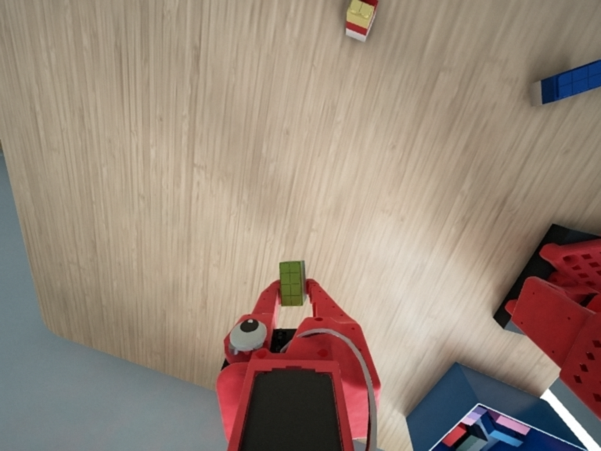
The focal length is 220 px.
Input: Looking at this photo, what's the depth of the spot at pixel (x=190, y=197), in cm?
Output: Somewhere near 23.4 centimeters.
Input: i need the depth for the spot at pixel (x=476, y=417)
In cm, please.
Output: Depth: 23.3 centimeters.
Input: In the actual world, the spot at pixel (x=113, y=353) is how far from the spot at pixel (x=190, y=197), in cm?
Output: That's roughly 29.7 centimeters.
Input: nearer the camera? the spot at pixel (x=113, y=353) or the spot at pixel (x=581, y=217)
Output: Looks like the spot at pixel (x=581, y=217).
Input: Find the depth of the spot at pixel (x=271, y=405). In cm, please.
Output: Around 6.1 centimeters.
